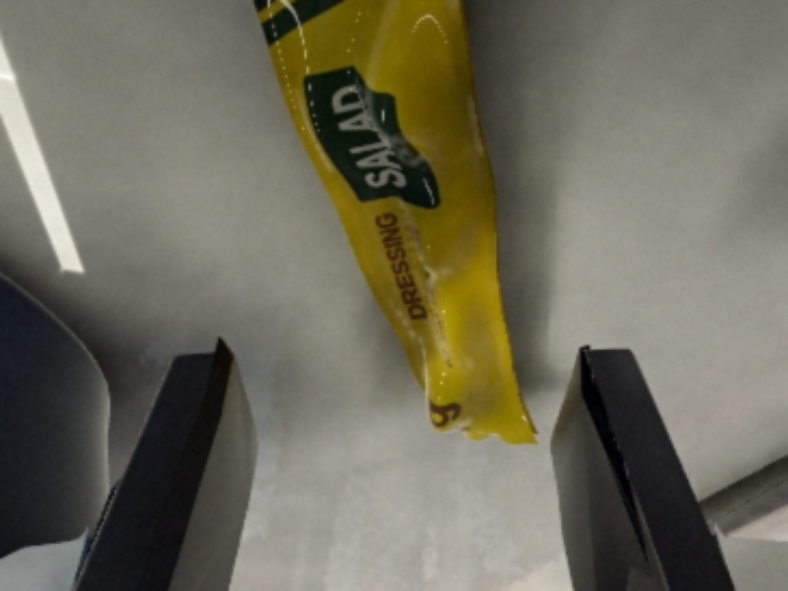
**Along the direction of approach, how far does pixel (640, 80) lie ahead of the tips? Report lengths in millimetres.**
17 millimeters

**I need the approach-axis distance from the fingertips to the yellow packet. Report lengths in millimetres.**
7 millimeters

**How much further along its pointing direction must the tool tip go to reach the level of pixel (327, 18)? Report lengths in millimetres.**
14 millimeters

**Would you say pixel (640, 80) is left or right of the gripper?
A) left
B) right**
B) right

